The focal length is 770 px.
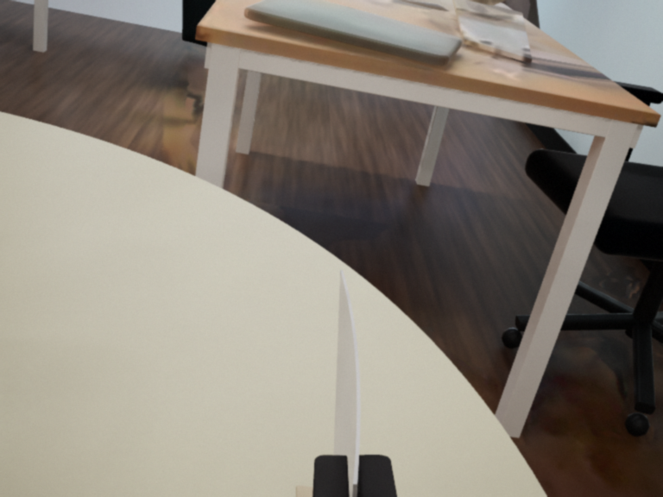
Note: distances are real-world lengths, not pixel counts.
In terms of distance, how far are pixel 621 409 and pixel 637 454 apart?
166 millimetres

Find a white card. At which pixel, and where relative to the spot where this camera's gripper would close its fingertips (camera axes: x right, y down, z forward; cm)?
(345, 355), offset (0.0, -2.2, 4.5)

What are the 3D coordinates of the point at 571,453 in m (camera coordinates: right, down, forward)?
(0.518, 0.444, 1.669)

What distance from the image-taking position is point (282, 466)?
36.8 centimetres

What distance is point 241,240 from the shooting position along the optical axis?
1.885 feet

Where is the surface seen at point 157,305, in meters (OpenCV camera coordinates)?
(-0.106, 0.035, 0.472)

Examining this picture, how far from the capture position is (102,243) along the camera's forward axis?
20.81 inches

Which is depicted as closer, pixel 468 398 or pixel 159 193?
pixel 468 398

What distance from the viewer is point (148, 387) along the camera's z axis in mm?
401

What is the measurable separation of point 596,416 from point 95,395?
1642 mm

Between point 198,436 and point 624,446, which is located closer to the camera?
point 198,436

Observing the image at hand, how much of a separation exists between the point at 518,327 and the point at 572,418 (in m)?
0.286

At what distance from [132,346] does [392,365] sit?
0.152m

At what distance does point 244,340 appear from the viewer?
457 millimetres

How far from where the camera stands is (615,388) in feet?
6.371

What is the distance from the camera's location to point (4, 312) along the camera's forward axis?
0.435 m

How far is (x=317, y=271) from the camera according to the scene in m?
0.554

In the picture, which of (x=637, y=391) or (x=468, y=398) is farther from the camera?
(x=637, y=391)
